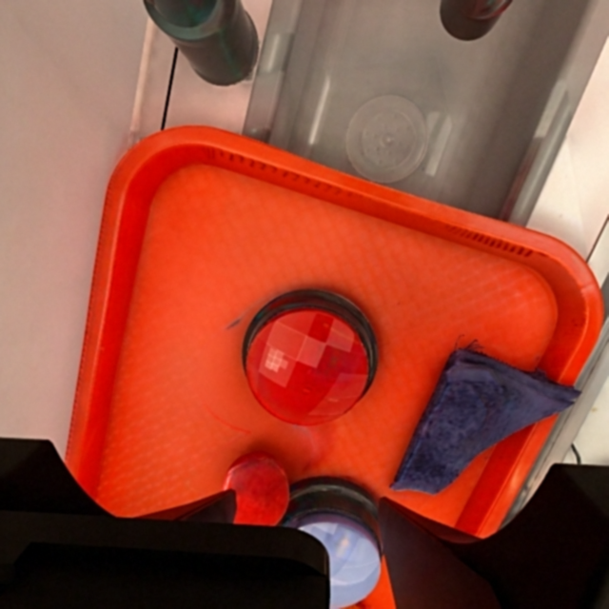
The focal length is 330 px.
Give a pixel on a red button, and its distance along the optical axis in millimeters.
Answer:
(300, 338), 180 millimeters

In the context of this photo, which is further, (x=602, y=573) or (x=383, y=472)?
(x=383, y=472)

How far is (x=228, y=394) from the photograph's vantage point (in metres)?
0.228

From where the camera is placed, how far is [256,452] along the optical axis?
0.220 metres

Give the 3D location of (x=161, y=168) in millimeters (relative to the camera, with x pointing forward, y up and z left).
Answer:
(194, 80, 85)

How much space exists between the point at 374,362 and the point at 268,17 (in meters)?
0.209

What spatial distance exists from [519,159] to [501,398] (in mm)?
144

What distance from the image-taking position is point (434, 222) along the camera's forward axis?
18.7 centimetres

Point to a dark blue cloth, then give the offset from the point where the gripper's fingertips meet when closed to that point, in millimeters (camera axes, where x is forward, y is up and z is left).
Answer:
[479, 395], offset (58, 30, -105)

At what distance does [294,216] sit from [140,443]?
19.7cm

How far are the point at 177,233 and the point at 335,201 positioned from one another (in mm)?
101

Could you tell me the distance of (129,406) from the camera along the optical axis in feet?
0.769

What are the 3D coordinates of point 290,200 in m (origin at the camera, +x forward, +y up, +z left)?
(0.199, 0.063, 0.008)

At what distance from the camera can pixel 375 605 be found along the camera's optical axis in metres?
0.259

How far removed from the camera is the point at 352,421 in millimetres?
227

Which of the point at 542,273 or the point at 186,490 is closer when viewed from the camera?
the point at 542,273

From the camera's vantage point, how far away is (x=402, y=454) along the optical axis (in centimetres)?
23.0

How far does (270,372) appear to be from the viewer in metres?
0.185

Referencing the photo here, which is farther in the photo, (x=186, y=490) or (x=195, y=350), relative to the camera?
(x=186, y=490)
